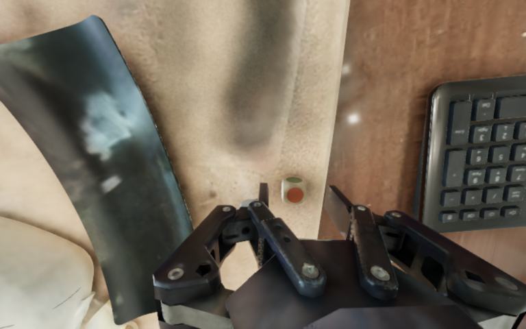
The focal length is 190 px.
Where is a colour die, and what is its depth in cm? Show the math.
Location: (292, 185)
Edges: (294, 176), (294, 205)
Size in the image = 205 - 176 = 29 px
Real size ≈ 2.8 cm
Depth = focal length * real size / size in the image = 190 * 2.8 / 29 = 18.3 cm
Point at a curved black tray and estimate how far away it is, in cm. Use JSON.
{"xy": [105, 184], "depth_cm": 18.6}
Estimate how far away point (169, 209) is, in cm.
19.1
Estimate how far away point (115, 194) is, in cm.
19.0
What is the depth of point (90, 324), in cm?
20.4
